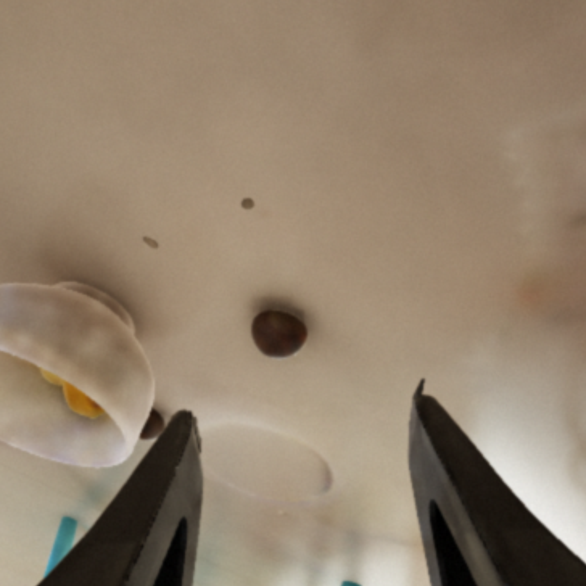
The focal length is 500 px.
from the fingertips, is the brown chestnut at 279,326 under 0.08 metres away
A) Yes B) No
B) No

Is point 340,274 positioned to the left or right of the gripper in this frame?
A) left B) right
B) right

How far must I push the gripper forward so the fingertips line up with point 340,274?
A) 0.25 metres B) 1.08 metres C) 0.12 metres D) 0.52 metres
C) 0.12 metres

